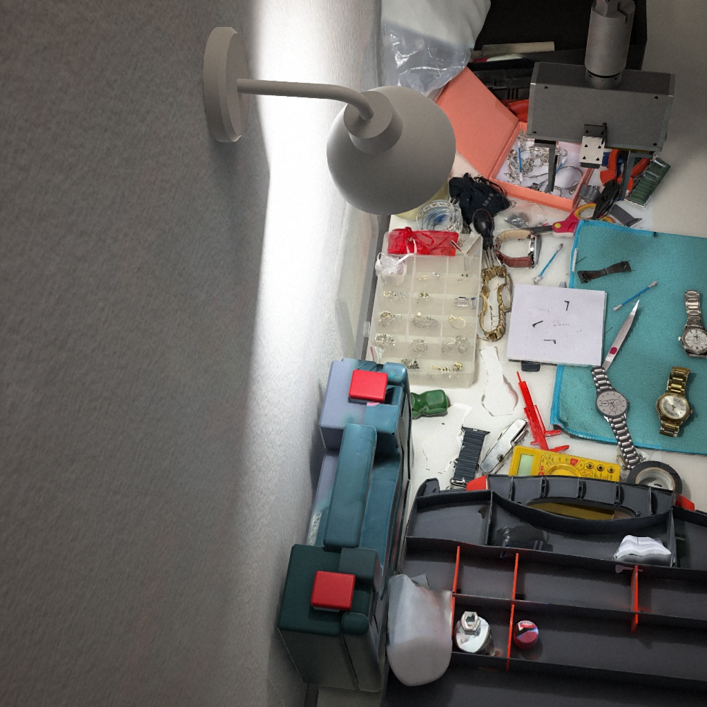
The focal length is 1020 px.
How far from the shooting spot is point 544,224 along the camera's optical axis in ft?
4.66

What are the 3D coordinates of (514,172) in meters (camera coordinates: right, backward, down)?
(0.232, -1.469, -0.261)

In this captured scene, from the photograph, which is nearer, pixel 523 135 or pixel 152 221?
pixel 152 221

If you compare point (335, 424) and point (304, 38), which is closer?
point (304, 38)

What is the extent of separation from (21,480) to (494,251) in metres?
1.01

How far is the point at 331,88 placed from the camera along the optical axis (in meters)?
0.69

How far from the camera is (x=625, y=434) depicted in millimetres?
1214

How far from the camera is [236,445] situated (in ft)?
2.62

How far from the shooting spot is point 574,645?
1035mm

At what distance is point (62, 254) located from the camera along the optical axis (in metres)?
0.47

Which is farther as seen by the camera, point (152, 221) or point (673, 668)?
point (673, 668)

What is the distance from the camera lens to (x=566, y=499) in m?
1.13

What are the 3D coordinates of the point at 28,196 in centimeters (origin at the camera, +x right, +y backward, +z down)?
(-13.9, -43.6, -6.7)

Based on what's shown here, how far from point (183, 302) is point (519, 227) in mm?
849

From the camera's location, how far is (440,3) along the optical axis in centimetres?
138.4

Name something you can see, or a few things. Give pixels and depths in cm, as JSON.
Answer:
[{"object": "teal tool case", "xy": [344, 621], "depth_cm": 92.0}, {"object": "plastic bag", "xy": [427, 616], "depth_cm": 102.1}, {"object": "clear compartment box", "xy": [436, 308], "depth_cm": 133.6}, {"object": "silver watch", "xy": [615, 401], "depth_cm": 123.4}, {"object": "scissors", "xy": [573, 221], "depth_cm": 140.8}]

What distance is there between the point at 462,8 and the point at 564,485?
688 mm

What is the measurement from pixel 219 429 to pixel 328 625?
27.5 centimetres
